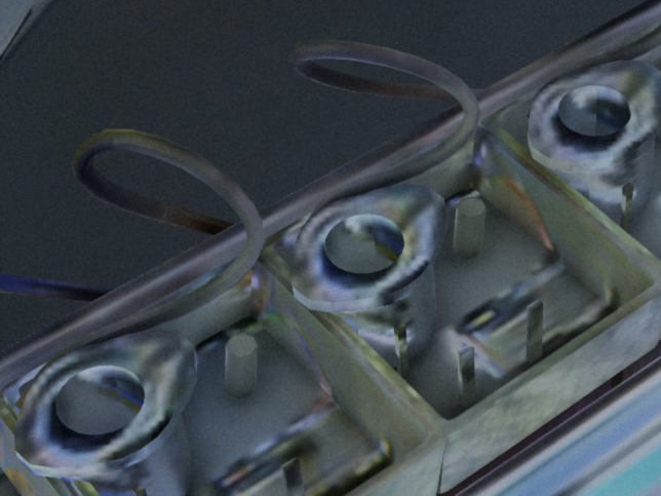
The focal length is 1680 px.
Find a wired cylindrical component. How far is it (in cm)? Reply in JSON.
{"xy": [95, 397], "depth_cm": 26.3}
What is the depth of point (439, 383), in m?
0.28
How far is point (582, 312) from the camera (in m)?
0.29
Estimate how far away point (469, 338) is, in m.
0.29
